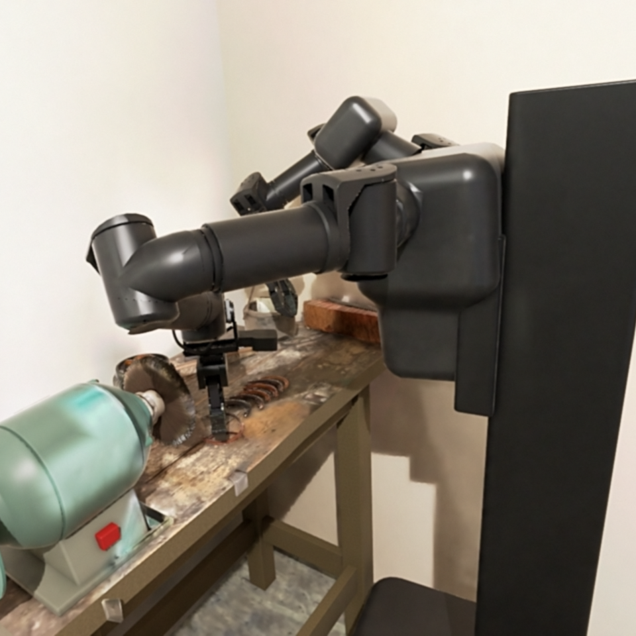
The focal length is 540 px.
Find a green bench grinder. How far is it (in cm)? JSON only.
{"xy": [16, 499], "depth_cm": 66.8}
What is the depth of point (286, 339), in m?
1.552
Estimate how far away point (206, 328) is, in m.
0.848
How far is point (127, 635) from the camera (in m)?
1.450
